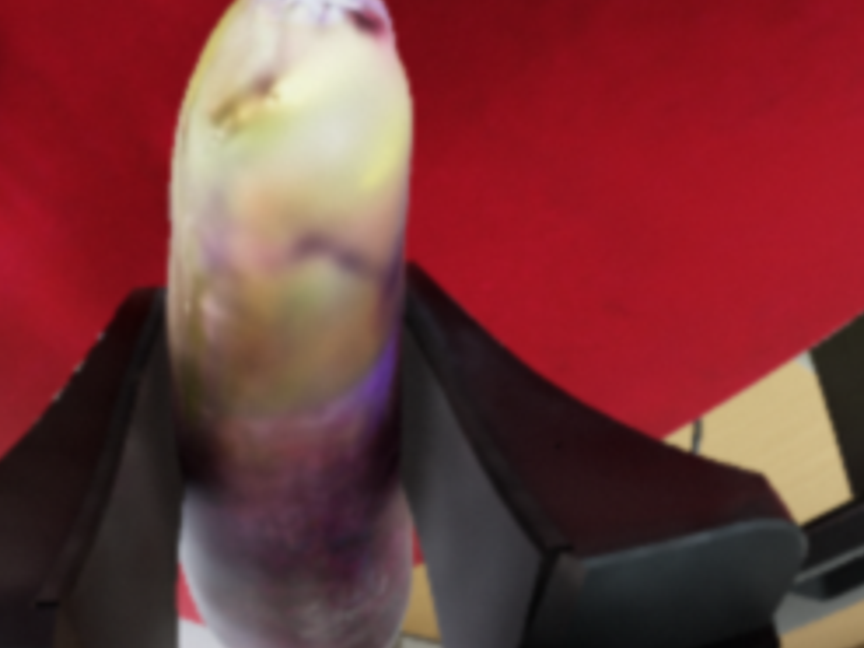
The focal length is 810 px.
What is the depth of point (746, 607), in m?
0.056
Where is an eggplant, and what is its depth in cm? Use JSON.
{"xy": [330, 513], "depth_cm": 10.2}
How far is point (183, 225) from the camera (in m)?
0.089
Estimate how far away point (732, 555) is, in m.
0.051
